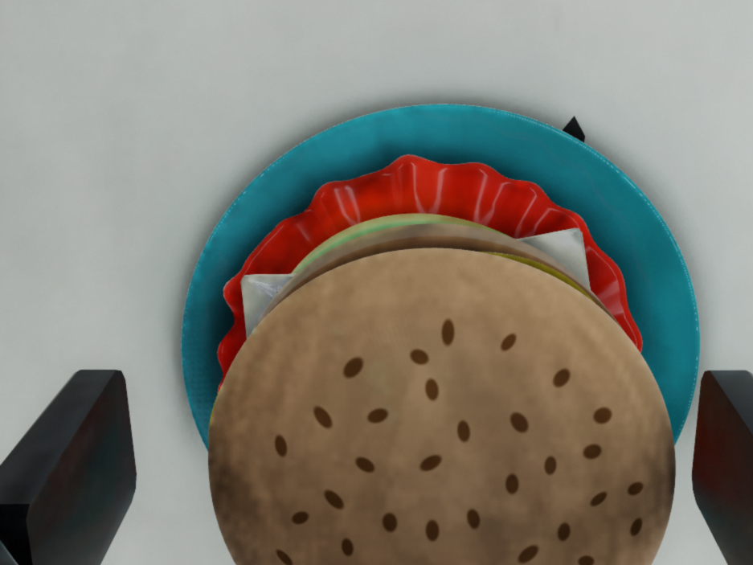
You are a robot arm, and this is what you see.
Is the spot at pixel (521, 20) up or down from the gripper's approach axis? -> up
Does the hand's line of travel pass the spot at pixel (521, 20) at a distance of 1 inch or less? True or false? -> false
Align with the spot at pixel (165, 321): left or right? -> left
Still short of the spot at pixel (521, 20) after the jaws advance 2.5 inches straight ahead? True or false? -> false
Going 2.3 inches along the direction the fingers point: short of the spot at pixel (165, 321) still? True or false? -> false
